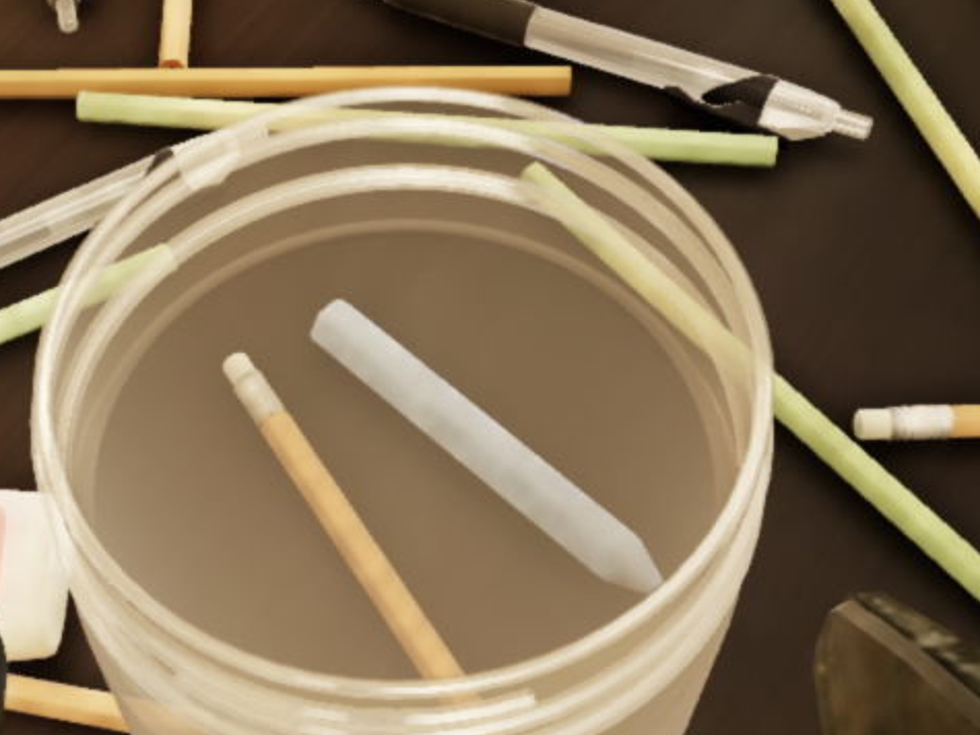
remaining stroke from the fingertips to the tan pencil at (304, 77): 23.8 centimetres.
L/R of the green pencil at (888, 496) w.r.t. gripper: Right.
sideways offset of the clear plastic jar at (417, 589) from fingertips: Right: 0.6 centimetres.
